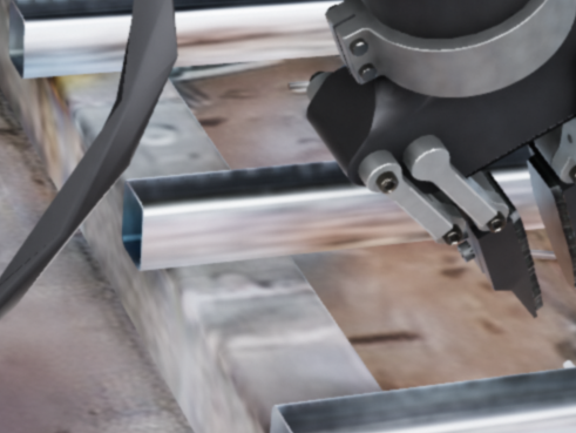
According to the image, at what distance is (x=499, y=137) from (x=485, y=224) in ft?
0.111

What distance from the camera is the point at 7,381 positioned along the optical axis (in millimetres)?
818

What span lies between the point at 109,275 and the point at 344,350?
0.127 metres

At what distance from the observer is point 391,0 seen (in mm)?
647

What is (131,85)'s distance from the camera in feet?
1.152

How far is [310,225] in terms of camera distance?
31.05 inches

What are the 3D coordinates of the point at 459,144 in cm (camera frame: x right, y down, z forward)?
(4.4, -1.8, 69.8)

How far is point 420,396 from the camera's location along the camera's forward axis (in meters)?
0.684

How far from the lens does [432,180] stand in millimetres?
693

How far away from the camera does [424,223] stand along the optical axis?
2.312ft

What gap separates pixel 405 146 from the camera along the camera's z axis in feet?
2.258

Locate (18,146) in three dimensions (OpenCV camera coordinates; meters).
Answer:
(-0.094, -0.025, 0.955)

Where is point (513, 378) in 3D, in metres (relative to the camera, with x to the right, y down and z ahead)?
(0.058, 0.042, 0.695)

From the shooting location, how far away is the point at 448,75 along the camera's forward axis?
658 millimetres
